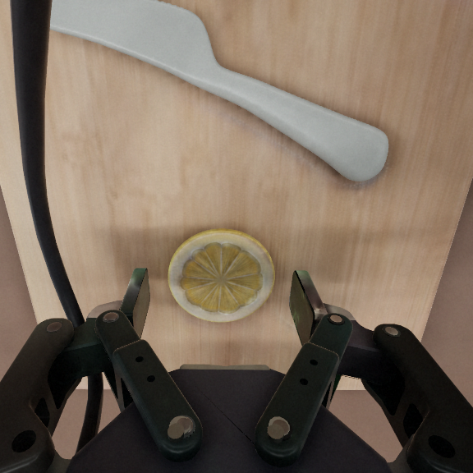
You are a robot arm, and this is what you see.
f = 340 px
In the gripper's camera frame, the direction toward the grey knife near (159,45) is up.
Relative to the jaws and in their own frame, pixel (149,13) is 29mm left, 121mm up and 8mm forward.
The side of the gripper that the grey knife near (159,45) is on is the left.
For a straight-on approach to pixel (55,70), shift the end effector 73mm left and 100mm up.
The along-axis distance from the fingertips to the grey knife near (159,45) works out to 7mm.
